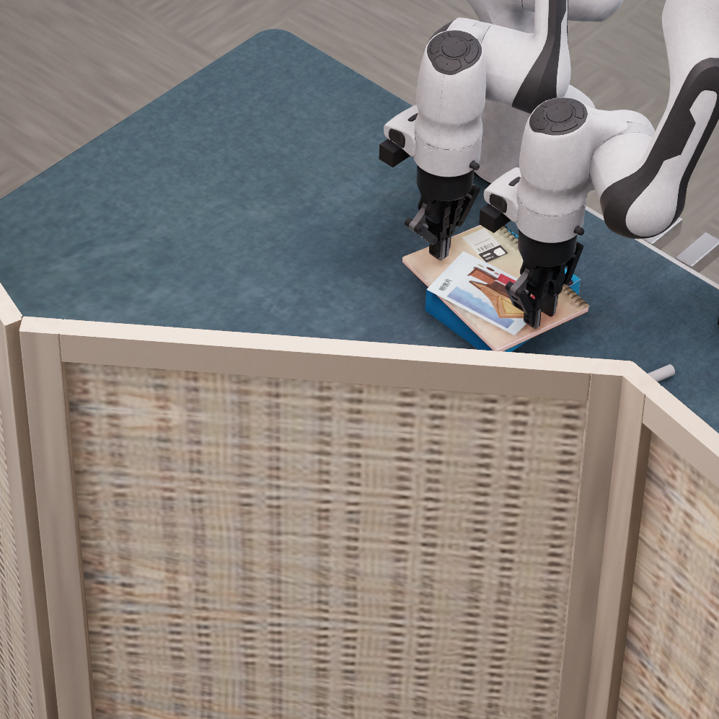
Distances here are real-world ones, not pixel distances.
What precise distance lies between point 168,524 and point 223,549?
0.053 m

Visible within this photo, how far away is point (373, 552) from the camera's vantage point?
82.84 inches

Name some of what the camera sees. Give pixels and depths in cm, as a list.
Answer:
- white picture card (479, 292): 331.8 cm

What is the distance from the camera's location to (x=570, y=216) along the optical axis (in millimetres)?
3101

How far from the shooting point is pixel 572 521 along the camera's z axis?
2.057 m

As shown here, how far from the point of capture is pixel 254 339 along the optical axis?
193.7cm

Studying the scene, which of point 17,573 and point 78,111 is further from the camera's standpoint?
point 78,111

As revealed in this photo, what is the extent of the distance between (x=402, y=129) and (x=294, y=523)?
47.78 inches

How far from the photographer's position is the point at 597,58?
5003 mm

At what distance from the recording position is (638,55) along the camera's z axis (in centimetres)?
501.4

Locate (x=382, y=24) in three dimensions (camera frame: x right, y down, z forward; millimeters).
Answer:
(47, -685, 5061)

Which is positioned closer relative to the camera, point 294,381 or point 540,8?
point 294,381

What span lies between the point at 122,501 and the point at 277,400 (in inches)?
7.37

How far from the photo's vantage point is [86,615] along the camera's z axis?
86.29 inches

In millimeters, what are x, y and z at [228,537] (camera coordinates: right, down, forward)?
(-112, 152, 2106)

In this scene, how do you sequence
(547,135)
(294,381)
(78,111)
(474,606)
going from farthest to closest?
(78,111) → (547,135) → (474,606) → (294,381)

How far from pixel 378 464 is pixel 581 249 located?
49.68 inches

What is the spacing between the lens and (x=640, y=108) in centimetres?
489.2
